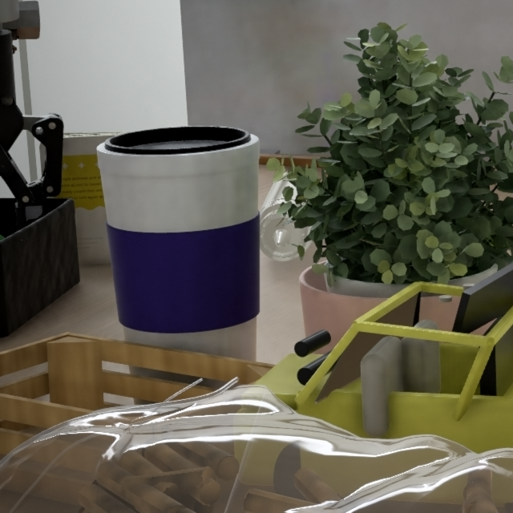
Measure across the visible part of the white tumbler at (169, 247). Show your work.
Real size: about 8.4 cm
Edge pixels: (109, 247), (259, 247)
Size in the image = 259 - 109 = 150 px
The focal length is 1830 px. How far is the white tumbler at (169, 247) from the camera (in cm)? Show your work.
Distance = focal length * real size / size in the image = 1830 * 8.4 / 150 = 102.5 cm
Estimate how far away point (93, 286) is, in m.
1.386
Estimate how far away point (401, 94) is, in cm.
97.6
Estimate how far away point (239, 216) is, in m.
1.015
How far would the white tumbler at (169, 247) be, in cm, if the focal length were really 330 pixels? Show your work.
Distance = focal length * real size / size in the image = 330 * 8.4 / 150 = 18.5 cm
